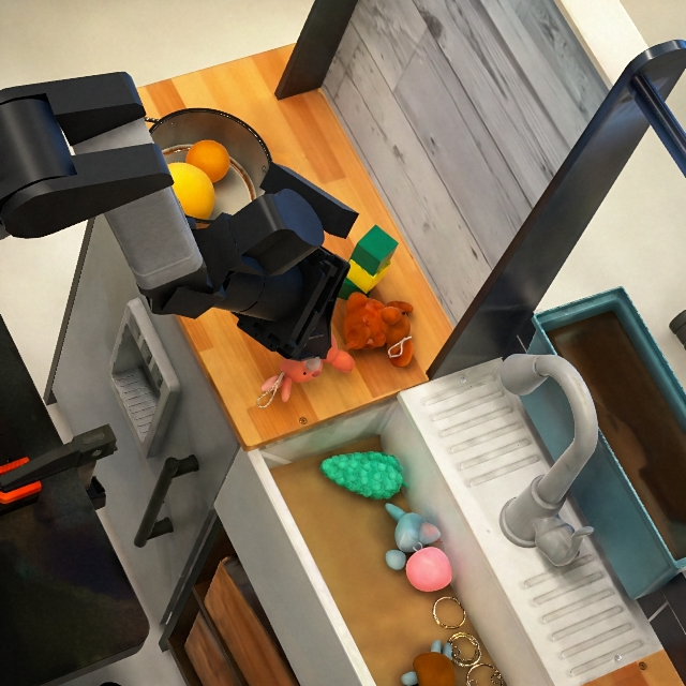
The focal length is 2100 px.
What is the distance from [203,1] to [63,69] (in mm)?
233

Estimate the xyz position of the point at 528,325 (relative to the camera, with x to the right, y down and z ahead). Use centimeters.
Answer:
(17.5, -1.7, 197.0)

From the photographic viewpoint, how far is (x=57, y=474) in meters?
1.728

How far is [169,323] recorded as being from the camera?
2.042m

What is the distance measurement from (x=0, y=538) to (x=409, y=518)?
0.473 meters

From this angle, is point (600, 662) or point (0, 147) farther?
point (600, 662)

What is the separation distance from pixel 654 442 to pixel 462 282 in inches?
10.15

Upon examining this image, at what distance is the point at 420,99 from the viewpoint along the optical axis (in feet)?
6.455

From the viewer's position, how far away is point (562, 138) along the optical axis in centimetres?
177.3

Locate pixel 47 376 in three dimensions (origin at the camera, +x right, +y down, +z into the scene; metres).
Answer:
(-0.360, 0.041, 2.556)

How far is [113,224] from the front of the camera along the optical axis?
5.189 ft

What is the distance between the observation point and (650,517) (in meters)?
1.828

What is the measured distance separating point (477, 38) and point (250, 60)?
1.183 feet

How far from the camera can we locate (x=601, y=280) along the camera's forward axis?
2.820 metres

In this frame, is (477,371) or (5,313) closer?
(477,371)

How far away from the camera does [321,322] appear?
189.3 centimetres

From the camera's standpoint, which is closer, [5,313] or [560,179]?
[560,179]
